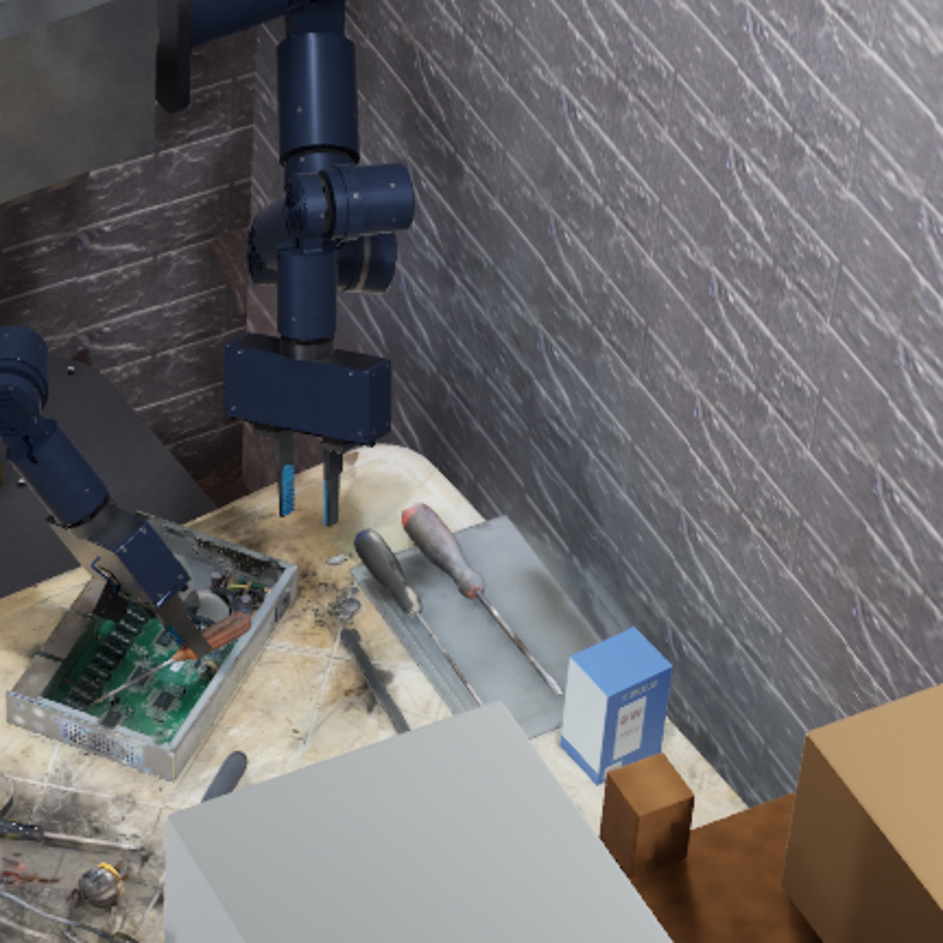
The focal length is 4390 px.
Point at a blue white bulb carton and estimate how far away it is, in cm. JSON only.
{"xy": [621, 669], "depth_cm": 416.1}
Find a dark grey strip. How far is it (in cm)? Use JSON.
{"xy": [383, 697], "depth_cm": 428.2}
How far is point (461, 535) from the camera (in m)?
4.457
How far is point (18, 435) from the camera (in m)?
4.026
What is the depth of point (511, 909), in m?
2.300
